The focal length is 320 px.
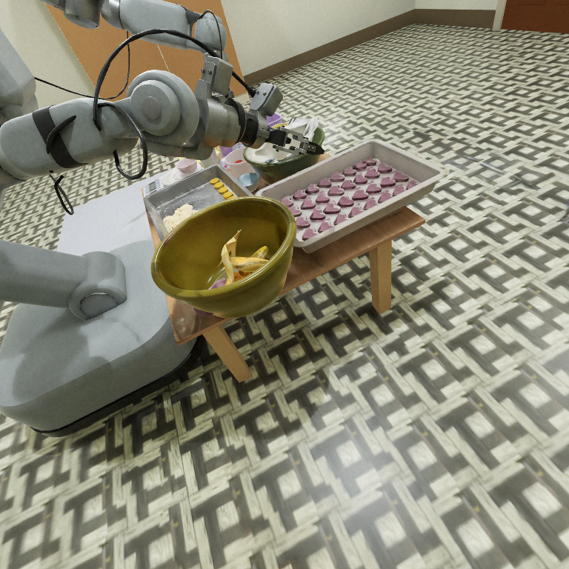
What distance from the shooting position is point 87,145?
1.403 ft

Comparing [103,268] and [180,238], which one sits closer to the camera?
[180,238]

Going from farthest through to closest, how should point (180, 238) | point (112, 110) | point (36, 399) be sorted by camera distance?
point (36, 399) > point (180, 238) > point (112, 110)

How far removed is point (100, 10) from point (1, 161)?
751mm

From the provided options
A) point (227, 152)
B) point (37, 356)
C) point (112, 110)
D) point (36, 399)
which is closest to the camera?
point (112, 110)

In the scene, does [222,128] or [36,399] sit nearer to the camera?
[222,128]

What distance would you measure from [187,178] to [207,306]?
737mm

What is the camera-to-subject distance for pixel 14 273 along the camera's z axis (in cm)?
82.8

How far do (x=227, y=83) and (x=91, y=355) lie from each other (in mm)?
782

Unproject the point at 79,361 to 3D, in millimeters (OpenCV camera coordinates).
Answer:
(-562, 213, 871)

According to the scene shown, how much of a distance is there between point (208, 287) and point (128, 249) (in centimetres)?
56.7

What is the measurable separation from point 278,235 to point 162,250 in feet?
0.887

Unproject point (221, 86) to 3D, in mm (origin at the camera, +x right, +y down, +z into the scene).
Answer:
(-91, -289, 463)

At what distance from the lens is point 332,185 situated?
0.930 metres

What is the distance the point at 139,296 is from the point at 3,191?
16.13 inches

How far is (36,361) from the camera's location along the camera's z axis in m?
0.903

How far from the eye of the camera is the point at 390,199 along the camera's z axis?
742 millimetres

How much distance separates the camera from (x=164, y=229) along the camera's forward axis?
1.031m

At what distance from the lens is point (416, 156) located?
2.755 feet

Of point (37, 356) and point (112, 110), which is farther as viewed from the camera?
point (37, 356)

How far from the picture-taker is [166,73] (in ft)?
1.365

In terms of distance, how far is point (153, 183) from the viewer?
4.221 feet

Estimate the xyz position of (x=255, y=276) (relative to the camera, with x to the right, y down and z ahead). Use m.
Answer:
(-0.053, -0.014, 0.573)
